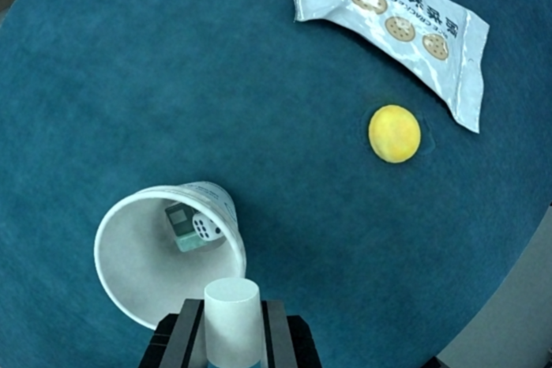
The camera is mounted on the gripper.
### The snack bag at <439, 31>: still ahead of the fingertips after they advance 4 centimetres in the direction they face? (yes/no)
yes

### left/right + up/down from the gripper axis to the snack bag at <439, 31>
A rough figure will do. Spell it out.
fifteen centimetres to the right / sixteen centimetres up

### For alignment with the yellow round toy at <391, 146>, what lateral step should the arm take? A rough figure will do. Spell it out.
eleven centimetres to the right

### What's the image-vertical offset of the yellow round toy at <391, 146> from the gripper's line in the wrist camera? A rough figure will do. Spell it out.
six centimetres up

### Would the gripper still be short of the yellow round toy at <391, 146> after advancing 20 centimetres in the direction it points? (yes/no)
no

